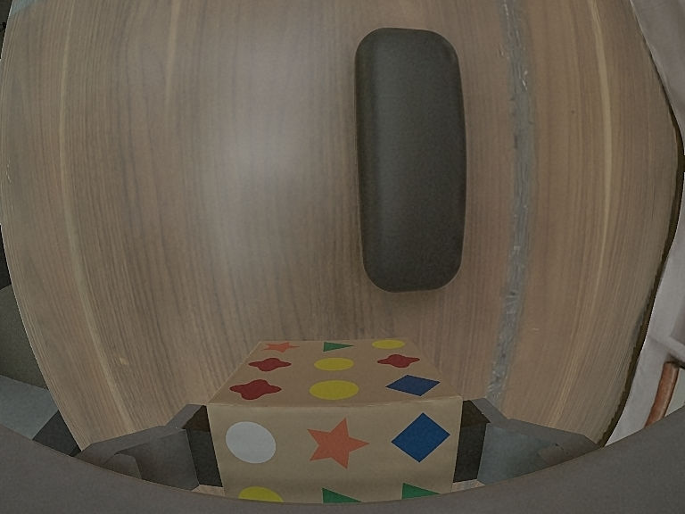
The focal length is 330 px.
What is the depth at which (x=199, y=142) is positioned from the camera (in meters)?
0.192

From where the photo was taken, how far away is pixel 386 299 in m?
0.227

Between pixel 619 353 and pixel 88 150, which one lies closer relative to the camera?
pixel 88 150

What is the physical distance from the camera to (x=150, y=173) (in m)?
0.195

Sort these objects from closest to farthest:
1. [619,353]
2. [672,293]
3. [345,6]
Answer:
1. [345,6]
2. [672,293]
3. [619,353]

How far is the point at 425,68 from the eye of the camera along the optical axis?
0.500 feet

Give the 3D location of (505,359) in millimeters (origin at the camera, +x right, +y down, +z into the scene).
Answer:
(139, 87, 247)

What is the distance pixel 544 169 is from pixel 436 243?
0.118 m

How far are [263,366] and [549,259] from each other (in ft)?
0.772

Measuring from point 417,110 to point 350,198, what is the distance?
0.237ft

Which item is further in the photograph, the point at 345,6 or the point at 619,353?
the point at 619,353

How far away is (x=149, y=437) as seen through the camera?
0.057 metres

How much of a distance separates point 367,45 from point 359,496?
0.633 feet

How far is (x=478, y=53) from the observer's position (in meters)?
0.184

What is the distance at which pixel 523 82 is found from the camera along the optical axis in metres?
0.190

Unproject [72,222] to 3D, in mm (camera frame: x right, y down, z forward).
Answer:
(-216, -27, 199)

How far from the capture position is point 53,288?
8.33 inches
